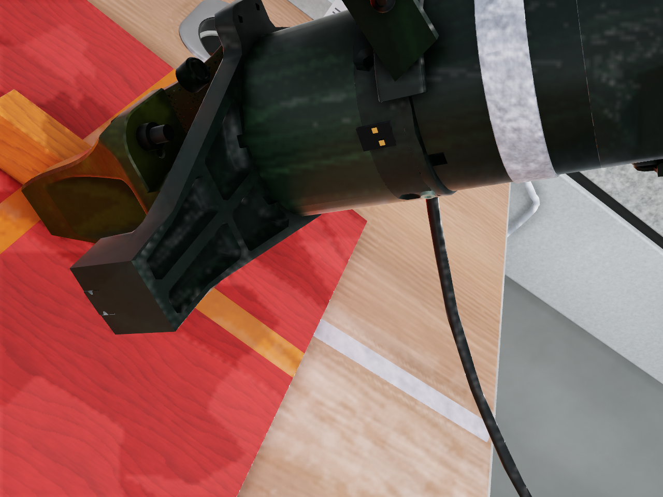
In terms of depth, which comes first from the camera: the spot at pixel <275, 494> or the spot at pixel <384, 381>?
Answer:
spot at pixel <275, 494>
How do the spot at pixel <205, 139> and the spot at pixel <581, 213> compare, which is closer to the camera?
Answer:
spot at pixel <205, 139>
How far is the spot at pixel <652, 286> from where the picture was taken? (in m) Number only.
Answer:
0.579
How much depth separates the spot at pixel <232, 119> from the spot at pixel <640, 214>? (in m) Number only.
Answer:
0.369
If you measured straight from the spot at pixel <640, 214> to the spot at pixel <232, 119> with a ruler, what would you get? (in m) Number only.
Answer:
0.476
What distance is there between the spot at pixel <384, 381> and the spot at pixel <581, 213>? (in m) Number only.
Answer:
0.320
